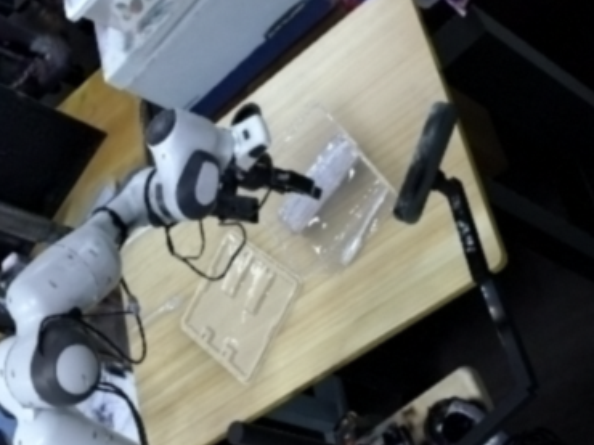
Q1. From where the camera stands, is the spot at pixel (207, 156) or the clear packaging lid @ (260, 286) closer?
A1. the spot at pixel (207, 156)

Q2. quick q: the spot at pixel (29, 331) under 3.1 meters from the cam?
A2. yes

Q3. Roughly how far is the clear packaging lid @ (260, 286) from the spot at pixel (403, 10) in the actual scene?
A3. ~0.60 meters

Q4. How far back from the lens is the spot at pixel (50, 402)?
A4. ~1.54 meters

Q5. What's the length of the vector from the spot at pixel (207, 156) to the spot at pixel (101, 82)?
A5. ~1.46 meters

